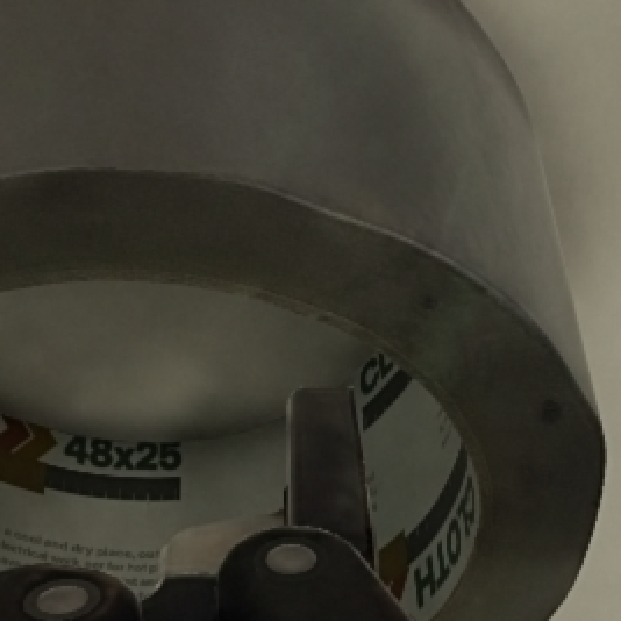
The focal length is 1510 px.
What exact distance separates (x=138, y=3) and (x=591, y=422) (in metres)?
0.059

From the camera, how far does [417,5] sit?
0.533 feet

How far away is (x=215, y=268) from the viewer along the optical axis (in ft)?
0.439

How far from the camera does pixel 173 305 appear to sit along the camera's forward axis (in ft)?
0.667

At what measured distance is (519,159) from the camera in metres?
0.164

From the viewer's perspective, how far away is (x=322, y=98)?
14.0cm

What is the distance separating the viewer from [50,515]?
20.6cm

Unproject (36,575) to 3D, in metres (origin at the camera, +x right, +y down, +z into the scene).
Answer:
(-0.022, 0.021, 0.117)

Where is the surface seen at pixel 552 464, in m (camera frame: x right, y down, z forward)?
(0.025, 0.016, 0.154)

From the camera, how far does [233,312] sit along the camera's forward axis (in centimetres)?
20.5

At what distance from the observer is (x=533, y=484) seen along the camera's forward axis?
6.17 inches

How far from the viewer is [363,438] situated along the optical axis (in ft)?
0.666

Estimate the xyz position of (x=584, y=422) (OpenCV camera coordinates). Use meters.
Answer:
(0.027, 0.011, 0.150)
